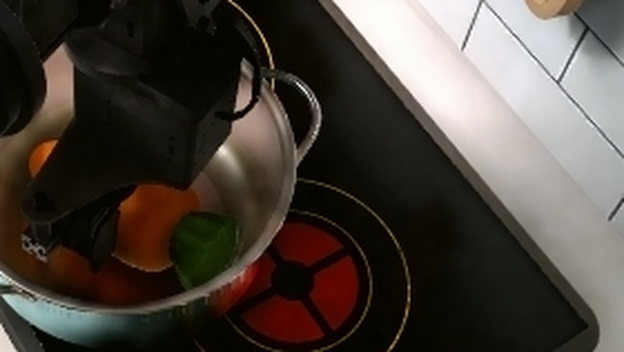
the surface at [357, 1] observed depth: 0.550 m
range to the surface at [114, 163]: 0.391 m
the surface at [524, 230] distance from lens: 0.495 m
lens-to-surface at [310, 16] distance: 0.537 m
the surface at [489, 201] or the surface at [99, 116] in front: The surface at [99, 116]
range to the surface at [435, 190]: 0.499 m
